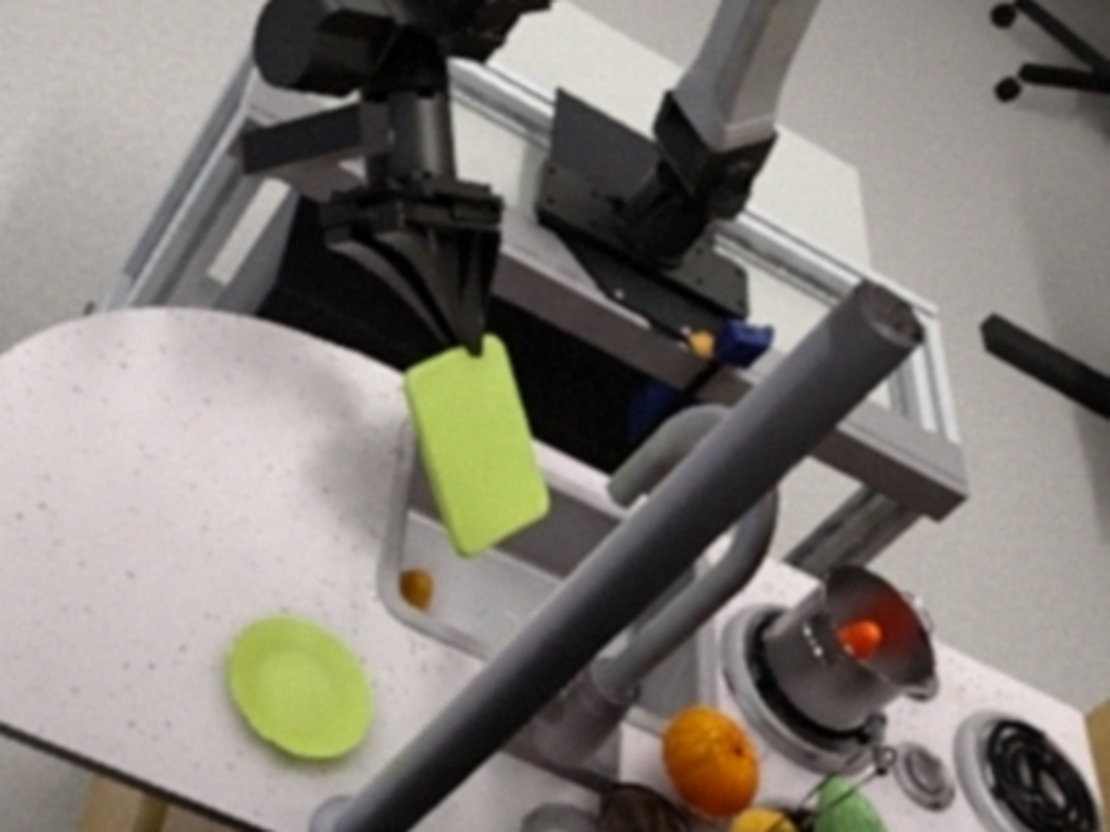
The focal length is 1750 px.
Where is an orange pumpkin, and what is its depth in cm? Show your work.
Position in the image: (689, 757)
Edge pixels: (670, 782), (751, 742)
Size in the image = √((751 − 670)² + (782 − 742)²) = 90 px
Actual size ≈ 5.7 cm
Distance = focal length × actual size / size in the image = 1750 × 5.7 / 90 = 110.8 cm
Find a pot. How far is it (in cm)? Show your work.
Position in the image: (823, 681)
Edge pixels: (803, 599), (900, 695)
Size in the image = √((900 − 803)² + (695 − 599)²) = 136 px
Actual size ≈ 8.5 cm
Distance = focal length × actual size / size in the image = 1750 × 8.5 / 136 = 109.4 cm
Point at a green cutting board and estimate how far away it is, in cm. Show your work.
Position in the image: (448, 422)
Edge pixels: (447, 352), (505, 536)
Size in the image = √((505 − 447)² + (536 − 352)²) = 193 px
Actual size ≈ 11.9 cm
Distance = focal length × actual size / size in the image = 1750 × 11.9 / 193 = 107.9 cm
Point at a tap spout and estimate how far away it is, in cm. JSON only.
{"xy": [721, 589], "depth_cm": 91.6}
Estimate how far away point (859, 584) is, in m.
1.172
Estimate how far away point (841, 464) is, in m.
1.418
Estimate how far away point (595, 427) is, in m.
1.478
